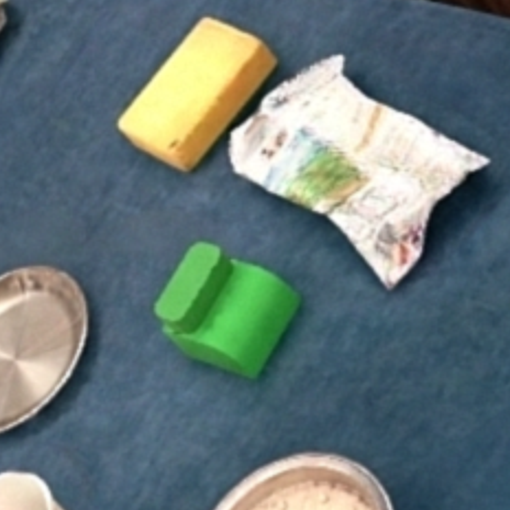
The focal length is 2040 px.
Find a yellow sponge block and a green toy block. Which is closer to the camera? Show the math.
Yellow sponge block: pixel (236, 64), depth ~ 146.6 cm
Green toy block: pixel (236, 306), depth ~ 132.6 cm
Compare the depths: 132.6 < 146.6
Answer: green toy block
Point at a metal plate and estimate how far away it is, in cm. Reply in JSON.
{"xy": [38, 337], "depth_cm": 145.7}
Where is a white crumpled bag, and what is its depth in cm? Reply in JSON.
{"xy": [317, 152], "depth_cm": 138.1}
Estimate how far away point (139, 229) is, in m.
1.47
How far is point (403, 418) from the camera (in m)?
1.25
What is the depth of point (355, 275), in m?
1.33
